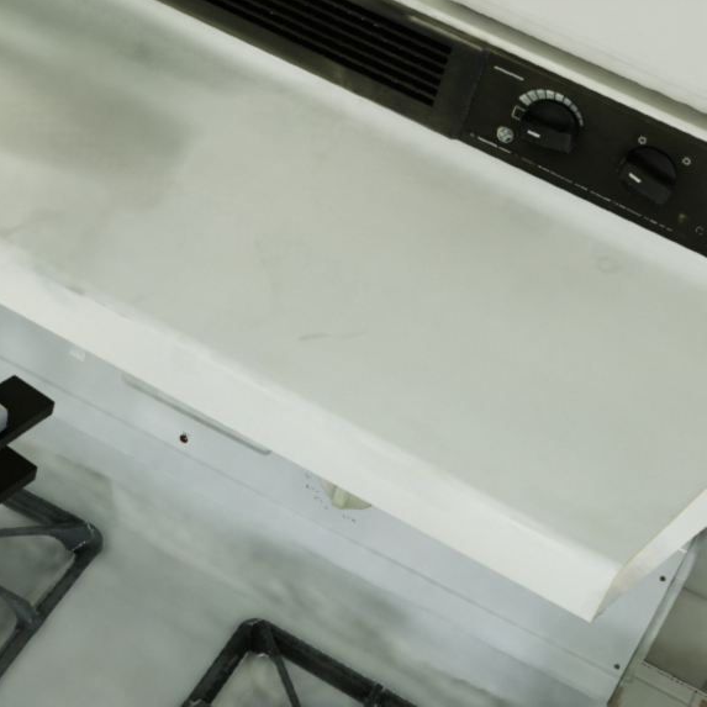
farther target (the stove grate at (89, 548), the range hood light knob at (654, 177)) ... the stove grate
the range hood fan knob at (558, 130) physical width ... 1 inch
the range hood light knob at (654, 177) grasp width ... 1 inch
